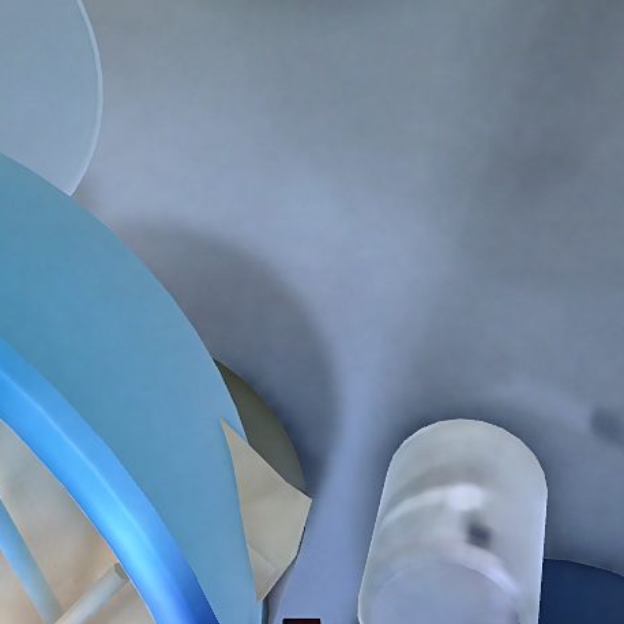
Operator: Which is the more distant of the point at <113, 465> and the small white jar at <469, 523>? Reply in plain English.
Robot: The small white jar at <469, 523>, it's more distant.
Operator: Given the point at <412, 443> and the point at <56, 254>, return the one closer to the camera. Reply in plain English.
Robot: The point at <56, 254>, it seems.
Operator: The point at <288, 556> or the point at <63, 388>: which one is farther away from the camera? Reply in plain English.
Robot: The point at <288, 556> lies farther out.
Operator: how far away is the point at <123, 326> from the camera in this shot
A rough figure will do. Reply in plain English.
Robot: 5 inches from the camera.
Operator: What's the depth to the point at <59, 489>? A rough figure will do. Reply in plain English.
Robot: 6 inches.
